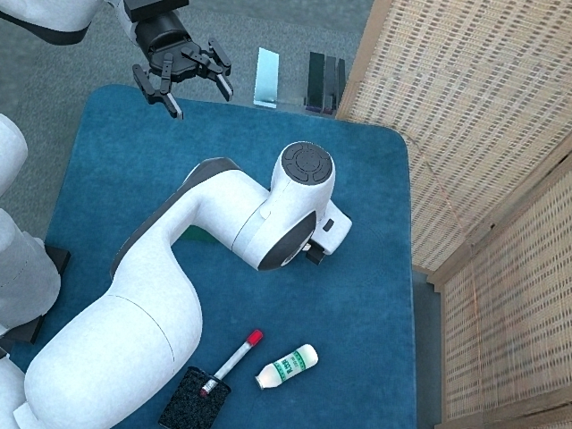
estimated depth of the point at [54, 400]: 0.478 meters
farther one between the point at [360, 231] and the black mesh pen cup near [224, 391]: the point at [360, 231]
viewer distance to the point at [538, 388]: 1.173 meters
